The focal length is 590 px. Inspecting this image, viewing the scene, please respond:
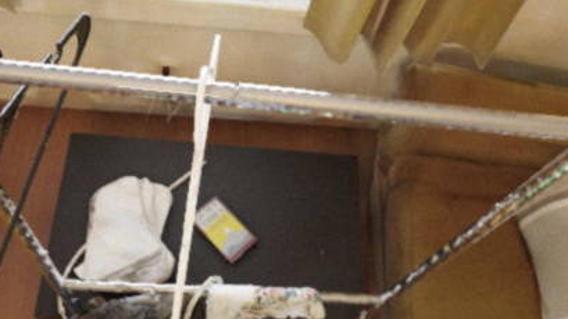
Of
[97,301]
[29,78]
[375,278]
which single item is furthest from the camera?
[375,278]

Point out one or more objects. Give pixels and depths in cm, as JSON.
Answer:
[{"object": "white hanger", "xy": [182, 260], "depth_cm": 64.5}, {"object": "white floral cloth", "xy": [239, 297], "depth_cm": 125.5}, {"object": "yellow book", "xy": [228, 244], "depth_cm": 171.2}, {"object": "cream rope", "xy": [186, 315], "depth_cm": 128.2}, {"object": "clothes rack", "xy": [449, 118], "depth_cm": 59.1}]

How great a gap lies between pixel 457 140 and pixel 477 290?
480 mm

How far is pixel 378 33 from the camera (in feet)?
5.523

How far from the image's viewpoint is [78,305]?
1391 mm

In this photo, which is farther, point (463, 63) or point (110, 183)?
point (463, 63)

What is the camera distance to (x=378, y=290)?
6.494 feet

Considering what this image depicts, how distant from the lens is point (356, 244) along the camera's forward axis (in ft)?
5.879

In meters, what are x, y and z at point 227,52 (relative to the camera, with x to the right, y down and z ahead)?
(-0.199, -0.377, 2.067)

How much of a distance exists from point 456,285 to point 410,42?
2.458 feet

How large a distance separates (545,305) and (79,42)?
1.551 meters

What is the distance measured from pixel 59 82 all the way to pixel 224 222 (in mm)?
1219

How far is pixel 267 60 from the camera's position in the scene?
2.113 meters

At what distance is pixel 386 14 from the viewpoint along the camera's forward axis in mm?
1605

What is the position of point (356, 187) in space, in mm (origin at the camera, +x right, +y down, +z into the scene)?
(230, 90, 1876)

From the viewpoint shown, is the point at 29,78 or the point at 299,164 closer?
the point at 29,78

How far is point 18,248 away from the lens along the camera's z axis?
2.083 meters

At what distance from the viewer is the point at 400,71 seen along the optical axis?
7.144ft
